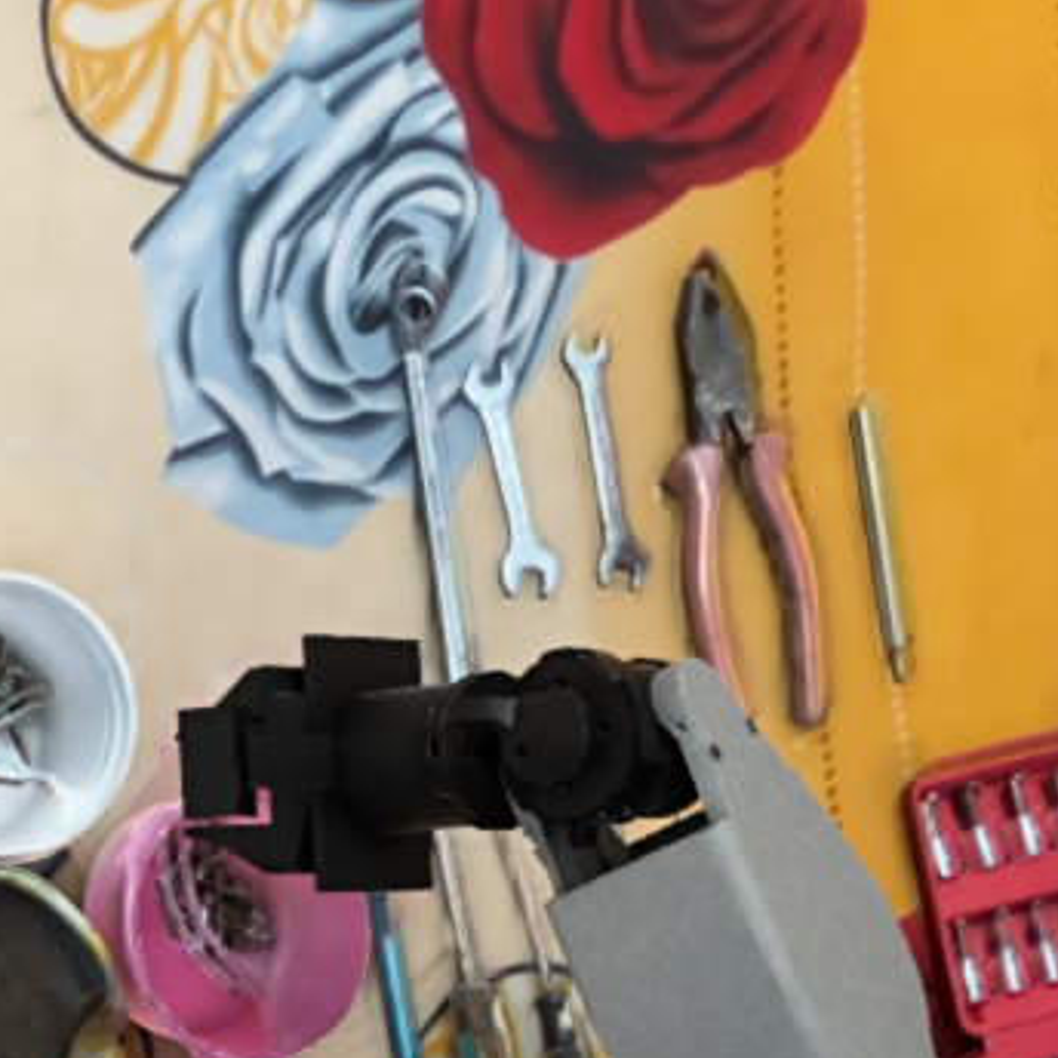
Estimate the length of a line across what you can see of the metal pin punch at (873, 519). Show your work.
Actual size ≈ 13.1 cm
Endpoints: (855, 406), (901, 685)
Size in the image = √((901 - 855)² + (685 - 406)²) = 283 px
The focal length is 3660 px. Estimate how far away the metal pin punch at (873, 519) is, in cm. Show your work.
Distance from the camera = focal length · actual size / size in the image = 3660 · 13.1 / 283 = 169.4 cm
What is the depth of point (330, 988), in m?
1.55
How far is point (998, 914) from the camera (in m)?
1.71
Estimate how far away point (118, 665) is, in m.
1.51
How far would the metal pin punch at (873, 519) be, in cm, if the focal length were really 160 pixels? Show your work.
Distance from the camera = focal length · actual size / size in the image = 160 · 13.1 / 283 = 7.4 cm
